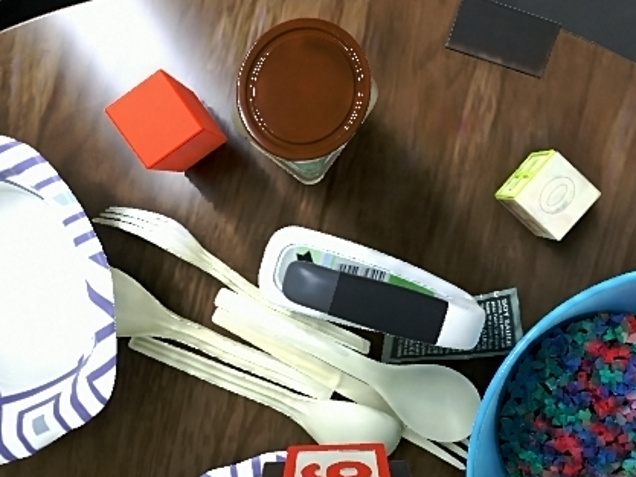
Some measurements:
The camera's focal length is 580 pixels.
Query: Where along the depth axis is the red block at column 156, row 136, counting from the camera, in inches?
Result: Approximately 9.2 in.
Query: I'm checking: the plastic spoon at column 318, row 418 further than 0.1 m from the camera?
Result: Yes.
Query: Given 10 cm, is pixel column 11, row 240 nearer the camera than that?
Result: No.
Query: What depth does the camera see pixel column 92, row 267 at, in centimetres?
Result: Approximately 25.1 cm.
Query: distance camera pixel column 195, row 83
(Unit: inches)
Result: Approximately 11.4 in.
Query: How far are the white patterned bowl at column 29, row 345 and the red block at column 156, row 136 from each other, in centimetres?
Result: Approximately 13.9 cm.
